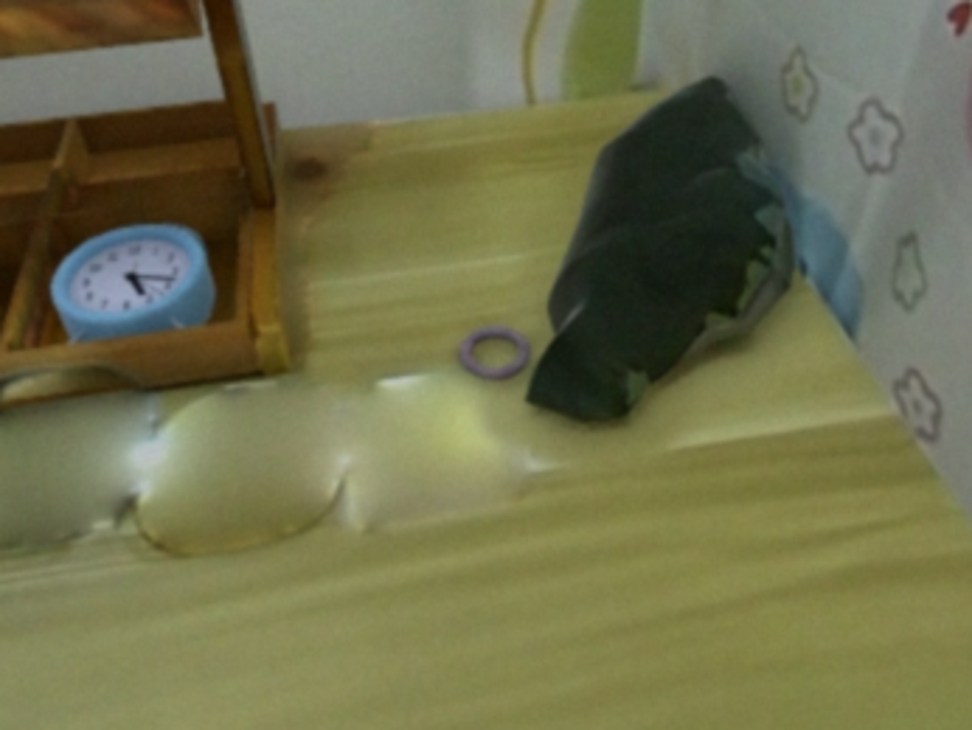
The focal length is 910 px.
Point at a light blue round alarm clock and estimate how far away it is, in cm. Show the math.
Position in the image: (139, 293)
Endpoints: (51, 292), (210, 269)
Apparent size = √((210 − 51)² + (292 − 269)²) = 161 px
Actual size ≈ 8.9 cm
Depth = focal length × actual size / apparent size = 910 × 8.9 / 161 = 50.3 cm
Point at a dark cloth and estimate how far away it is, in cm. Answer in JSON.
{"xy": [655, 231], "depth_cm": 50.2}
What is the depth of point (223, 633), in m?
0.409
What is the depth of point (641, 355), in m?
0.489
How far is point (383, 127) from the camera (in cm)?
72.3
